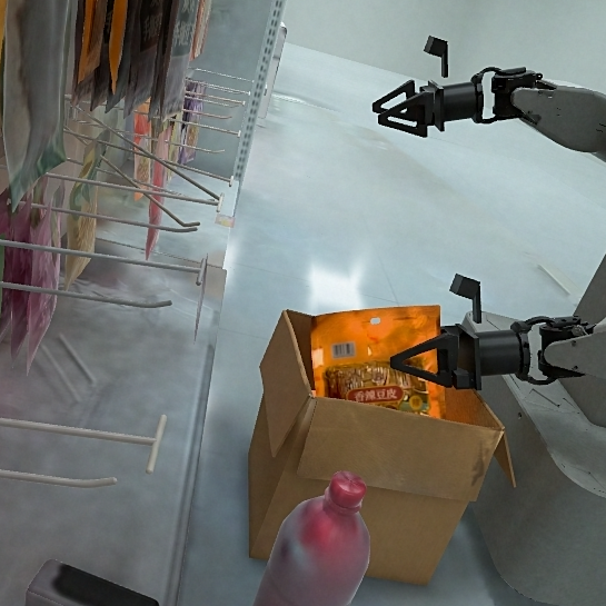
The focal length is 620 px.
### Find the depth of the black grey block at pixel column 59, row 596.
Roughly 508 mm.

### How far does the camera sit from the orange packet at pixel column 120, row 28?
It's about 686 mm away.

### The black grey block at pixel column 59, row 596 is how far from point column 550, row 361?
roughly 602 mm

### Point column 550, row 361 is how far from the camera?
Somewhere near 780 mm.

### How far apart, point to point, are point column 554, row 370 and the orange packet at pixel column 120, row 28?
Around 651 mm.

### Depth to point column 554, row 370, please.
Close to 793 mm.

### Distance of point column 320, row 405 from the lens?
704 mm, roughly.

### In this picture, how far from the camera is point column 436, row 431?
Close to 741 mm.

